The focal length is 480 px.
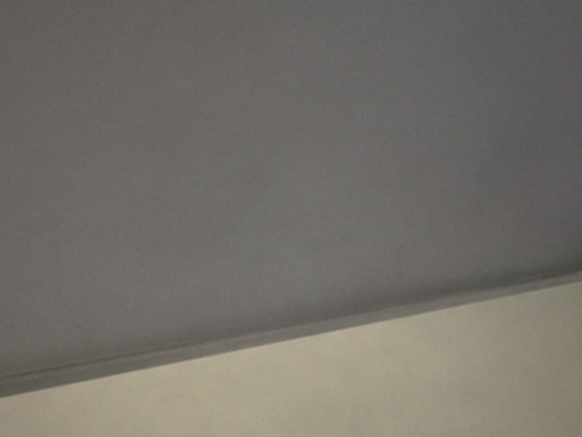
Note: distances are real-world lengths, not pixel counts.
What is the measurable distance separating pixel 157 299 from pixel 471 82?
36.9cm

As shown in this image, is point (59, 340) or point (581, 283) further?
point (581, 283)

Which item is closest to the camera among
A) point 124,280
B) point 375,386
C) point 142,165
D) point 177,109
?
point 177,109

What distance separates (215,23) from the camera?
0.341 m

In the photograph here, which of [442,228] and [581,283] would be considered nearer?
[442,228]

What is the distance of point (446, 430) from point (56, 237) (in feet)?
1.350

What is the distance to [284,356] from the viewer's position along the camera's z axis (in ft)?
1.767

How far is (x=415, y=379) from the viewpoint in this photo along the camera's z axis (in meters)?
0.516

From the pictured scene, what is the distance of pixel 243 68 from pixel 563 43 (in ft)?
0.899

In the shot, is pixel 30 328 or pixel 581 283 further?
pixel 581 283

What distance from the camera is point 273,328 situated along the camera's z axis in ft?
1.896

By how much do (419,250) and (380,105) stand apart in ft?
0.660

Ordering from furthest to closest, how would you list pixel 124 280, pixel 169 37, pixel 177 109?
pixel 124 280 → pixel 177 109 → pixel 169 37

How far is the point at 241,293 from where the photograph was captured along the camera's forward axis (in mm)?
528

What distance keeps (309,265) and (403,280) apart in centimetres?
12.7

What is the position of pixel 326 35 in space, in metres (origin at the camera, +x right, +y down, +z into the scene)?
(0.026, -0.136, 0.364)

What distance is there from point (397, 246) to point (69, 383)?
389mm

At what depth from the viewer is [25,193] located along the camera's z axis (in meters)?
0.393

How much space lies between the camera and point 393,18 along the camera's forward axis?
1.203 ft

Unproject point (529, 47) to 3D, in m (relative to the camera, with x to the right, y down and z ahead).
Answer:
(0.201, -0.143, 0.409)

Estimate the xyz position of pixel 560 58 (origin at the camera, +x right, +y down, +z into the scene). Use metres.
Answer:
(0.234, -0.139, 0.423)

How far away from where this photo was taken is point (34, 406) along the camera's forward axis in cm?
49.4

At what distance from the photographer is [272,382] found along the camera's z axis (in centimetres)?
51.4
